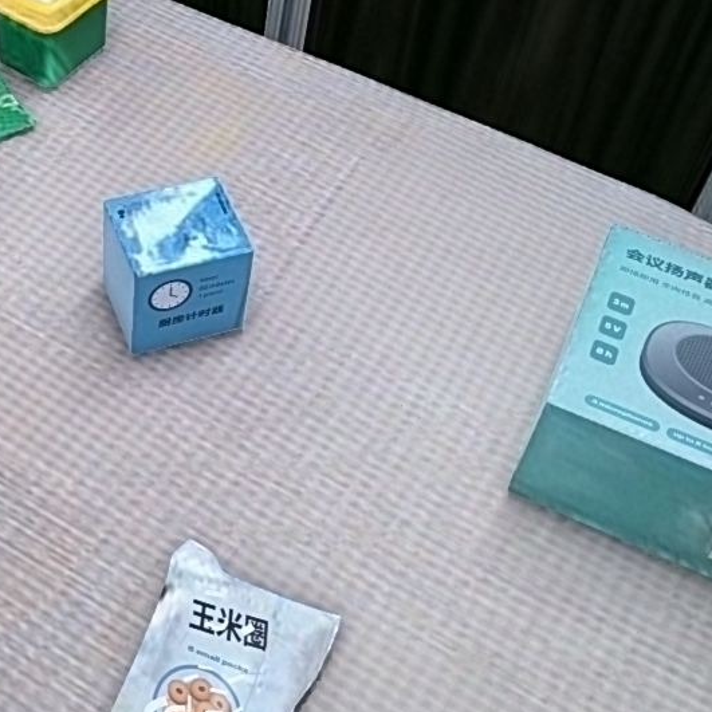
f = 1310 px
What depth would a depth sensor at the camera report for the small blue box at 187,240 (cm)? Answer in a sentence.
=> Relative to the camera, the small blue box at 187,240 sits at a depth of 82.8 cm.
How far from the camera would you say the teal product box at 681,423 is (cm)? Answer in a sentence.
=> From where the picture was taken, the teal product box at 681,423 is about 78.0 cm away.
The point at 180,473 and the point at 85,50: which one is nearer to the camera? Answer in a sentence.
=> Comparing the point at 180,473 with the point at 85,50, the nearer to the camera is the point at 180,473.
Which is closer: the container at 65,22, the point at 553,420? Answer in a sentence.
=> Between the container at 65,22 and the point at 553,420, the lens is nearest to the point at 553,420.
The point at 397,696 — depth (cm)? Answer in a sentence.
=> Measured from the camera, the point at 397,696 is 76.0 cm away.
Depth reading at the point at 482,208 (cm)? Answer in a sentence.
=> In this image, the depth of the point at 482,208 is roughly 100.5 cm.
